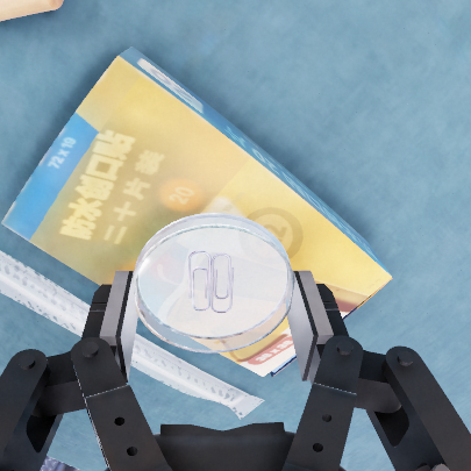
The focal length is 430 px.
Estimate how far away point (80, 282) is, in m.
0.222
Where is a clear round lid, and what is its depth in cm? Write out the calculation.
Pixel: (251, 250)
Edge pixels: (132, 283), (294, 283)
Size in the image = 294 - 132 = 162 px
Actual size: about 6.2 cm
Distance = focal length * actual size / size in the image = 430 * 6.2 / 162 = 16.5 cm
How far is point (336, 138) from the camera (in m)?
0.181
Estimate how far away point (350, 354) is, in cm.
11.8
